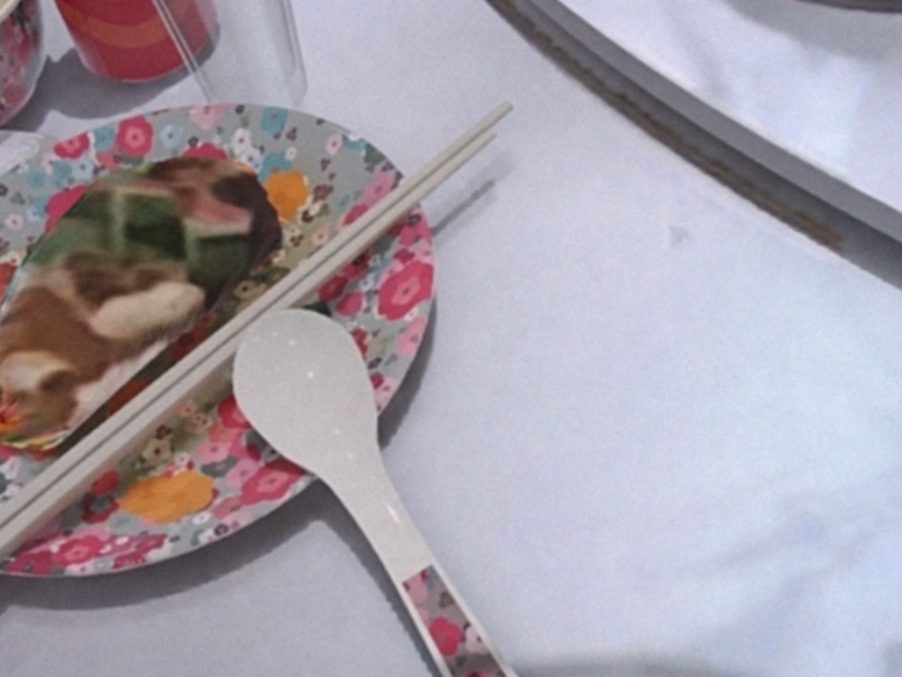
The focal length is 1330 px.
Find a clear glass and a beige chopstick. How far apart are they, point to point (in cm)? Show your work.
Clear glass: at (228, 15), depth ~ 49.4 cm
Beige chopstick: at (18, 529), depth ~ 40.4 cm
Gap in the image plane ~ 19.0 cm
Depth gap = 49.4 - 40.4 = 9.0 cm
Straight-line distance = sqrt(gap in the image plane**2 + depth gap**2) = sqrt(19.0**2 + 9.0**2) = 21.0 cm
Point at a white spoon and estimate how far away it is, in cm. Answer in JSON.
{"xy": [318, 416], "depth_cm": 40.6}
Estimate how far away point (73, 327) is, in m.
0.454
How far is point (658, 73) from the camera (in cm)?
45.6
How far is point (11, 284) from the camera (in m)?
0.508
